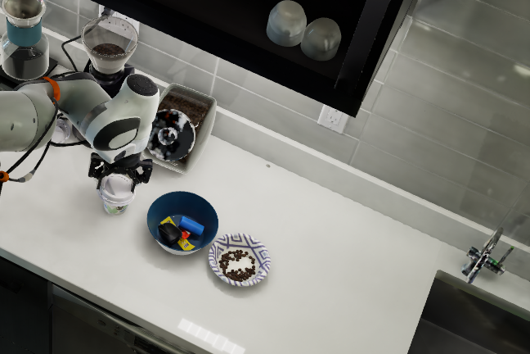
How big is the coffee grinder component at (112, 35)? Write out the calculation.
True size: about 13.4 cm
Edges: (81, 35), (138, 35)
Size in pixels = 138 - 81 = 57 px
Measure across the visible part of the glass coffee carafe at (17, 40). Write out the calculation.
True size: about 12.3 cm
Edges: (1, 40), (48, 40)
Size in pixels = 48 - 1 = 47 px
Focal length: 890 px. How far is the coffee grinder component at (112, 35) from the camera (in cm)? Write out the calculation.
Depth = focal length * true size / size in pixels = 890 * 13.4 / 57 = 209.2 cm
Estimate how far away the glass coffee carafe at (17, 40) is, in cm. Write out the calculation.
Depth = focal length * true size / size in pixels = 890 * 12.3 / 47 = 232.9 cm
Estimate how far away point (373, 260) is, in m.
2.241
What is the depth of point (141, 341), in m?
2.102
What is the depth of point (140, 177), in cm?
205.8
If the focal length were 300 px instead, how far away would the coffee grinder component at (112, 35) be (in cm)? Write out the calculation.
Depth = focal length * true size / size in pixels = 300 * 13.4 / 57 = 70.5 cm
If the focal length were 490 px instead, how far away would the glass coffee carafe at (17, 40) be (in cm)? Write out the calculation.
Depth = focal length * true size / size in pixels = 490 * 12.3 / 47 = 128.2 cm
